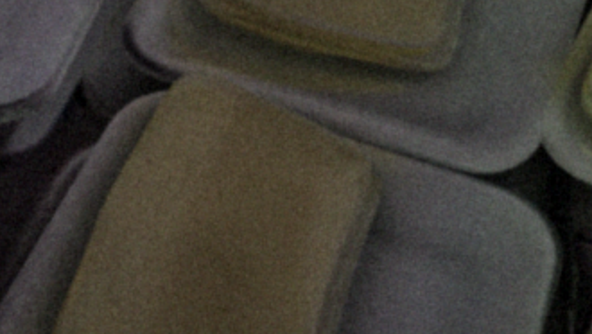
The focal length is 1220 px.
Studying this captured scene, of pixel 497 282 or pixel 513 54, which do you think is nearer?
pixel 497 282

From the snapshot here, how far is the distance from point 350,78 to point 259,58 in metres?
0.032

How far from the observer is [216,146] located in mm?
367

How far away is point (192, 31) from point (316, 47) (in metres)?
0.045

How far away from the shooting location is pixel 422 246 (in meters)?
0.373

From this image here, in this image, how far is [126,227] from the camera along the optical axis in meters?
0.345

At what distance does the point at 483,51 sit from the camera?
42.7cm

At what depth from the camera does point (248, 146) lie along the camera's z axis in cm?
36.9

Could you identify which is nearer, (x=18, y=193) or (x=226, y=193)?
(x=226, y=193)

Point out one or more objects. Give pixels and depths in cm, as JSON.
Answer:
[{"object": "cheese portion", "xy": [207, 325], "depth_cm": 33.0}]

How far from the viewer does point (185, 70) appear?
0.396m

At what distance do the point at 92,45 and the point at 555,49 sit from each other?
6.18 inches

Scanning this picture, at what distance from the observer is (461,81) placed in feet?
1.367

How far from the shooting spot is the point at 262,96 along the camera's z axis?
0.391 m

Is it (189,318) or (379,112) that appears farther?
(379,112)

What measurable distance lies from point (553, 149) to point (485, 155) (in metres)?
0.022

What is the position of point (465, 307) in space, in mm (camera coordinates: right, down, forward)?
(50, 41, 360)

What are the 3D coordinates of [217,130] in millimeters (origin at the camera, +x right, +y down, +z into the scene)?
(-24, -11, 371)
